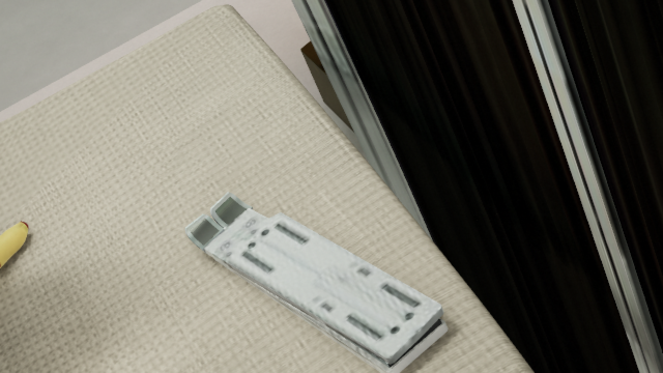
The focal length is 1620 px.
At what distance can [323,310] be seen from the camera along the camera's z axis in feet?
4.05

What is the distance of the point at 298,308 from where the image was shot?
4.119ft

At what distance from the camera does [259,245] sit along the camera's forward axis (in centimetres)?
132.5

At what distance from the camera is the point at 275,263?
1299 millimetres

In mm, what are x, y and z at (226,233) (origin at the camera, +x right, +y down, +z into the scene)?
(-88, 39, 1353)

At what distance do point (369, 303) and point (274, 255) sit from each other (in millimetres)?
118

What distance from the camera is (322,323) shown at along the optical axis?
1.23m

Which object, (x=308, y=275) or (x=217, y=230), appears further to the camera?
(x=217, y=230)

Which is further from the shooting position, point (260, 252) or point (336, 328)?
point (260, 252)

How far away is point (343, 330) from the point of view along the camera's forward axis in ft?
3.97

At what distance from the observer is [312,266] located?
1.28m

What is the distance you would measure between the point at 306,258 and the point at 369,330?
11.2 centimetres

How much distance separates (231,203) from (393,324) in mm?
241

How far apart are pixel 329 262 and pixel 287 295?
43 millimetres

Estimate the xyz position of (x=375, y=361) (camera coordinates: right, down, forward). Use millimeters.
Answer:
(32, 128, 1189)

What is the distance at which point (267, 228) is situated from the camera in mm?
1336

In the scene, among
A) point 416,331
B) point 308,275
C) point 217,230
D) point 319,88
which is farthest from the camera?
point 319,88
